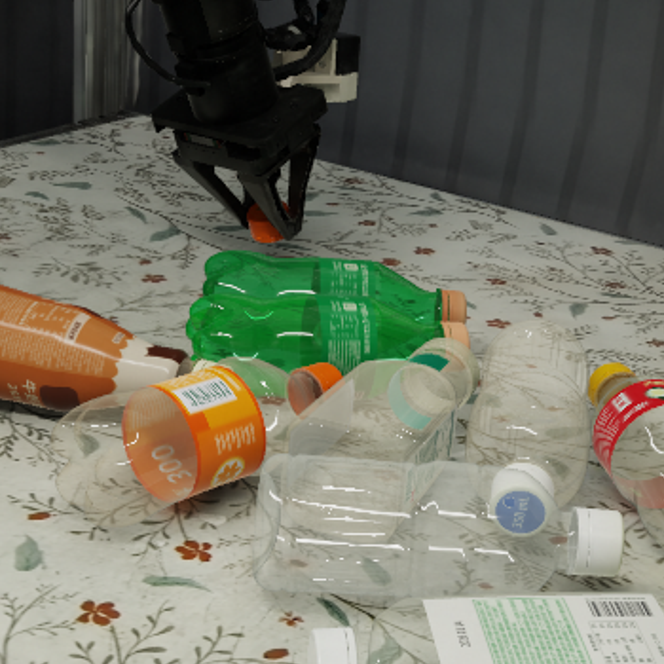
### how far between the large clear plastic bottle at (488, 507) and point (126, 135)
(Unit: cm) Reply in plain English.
approx 79.0 cm

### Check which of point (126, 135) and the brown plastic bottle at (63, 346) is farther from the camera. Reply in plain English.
Probably point (126, 135).

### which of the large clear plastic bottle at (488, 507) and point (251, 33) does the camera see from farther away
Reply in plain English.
It's point (251, 33).

